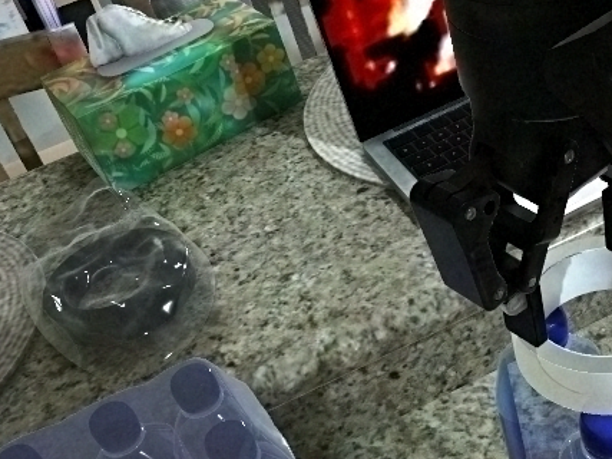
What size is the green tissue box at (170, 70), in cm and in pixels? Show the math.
True size ≈ 23.7 cm
Opposite edges: (64, 126), (270, 18)
Size in pixels = √((270 - 64)² + (126 - 18)²) = 233 px
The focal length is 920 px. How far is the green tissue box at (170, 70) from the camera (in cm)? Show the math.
Distance from the camera = focal length × true size / size in pixels = 920 × 23.7 / 233 = 93.6 cm
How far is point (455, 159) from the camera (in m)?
0.837
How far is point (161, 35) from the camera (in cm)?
95.6
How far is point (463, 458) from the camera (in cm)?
74.9
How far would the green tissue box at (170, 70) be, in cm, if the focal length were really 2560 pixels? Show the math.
Distance from the camera = focal length × true size / size in pixels = 2560 × 23.7 / 233 = 260.4 cm
